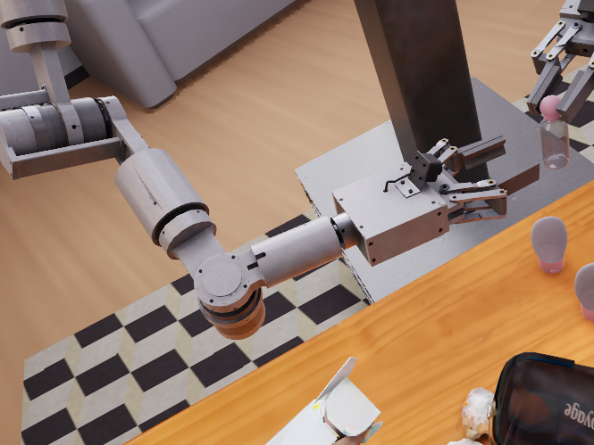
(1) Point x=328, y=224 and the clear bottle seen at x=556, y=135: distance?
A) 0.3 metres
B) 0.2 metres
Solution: A
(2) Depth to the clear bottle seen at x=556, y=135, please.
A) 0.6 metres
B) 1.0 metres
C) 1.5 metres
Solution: A
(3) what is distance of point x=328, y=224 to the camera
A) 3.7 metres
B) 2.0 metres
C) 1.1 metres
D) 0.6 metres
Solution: D
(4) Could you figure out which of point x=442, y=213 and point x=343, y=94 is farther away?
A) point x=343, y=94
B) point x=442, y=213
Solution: A
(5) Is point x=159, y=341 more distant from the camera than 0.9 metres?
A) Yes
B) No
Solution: A
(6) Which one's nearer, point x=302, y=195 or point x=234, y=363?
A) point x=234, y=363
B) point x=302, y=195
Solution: A
